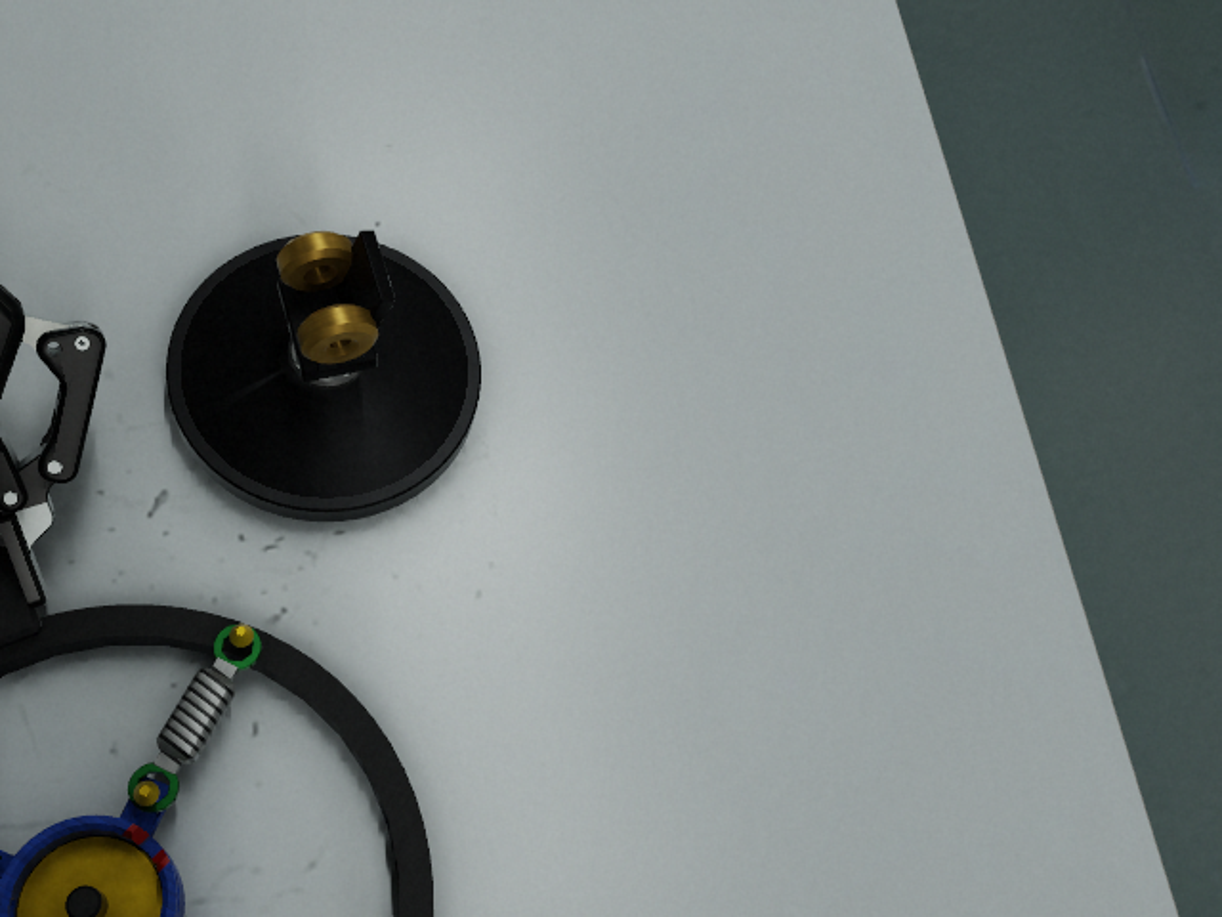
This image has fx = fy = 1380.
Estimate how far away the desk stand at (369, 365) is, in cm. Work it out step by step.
Physical span ≈ 13.1 cm
Endpoints: (174, 415), (475, 339)
Apparent span = sqrt((475 - 174)^2 + (415 - 339)^2) = 310 px
Depth = focal length * physical span / apparent span = 1380 * 13.1 / 310 = 58.3 cm
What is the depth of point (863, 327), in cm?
66.6
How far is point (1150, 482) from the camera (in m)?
1.550
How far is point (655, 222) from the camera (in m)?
0.666
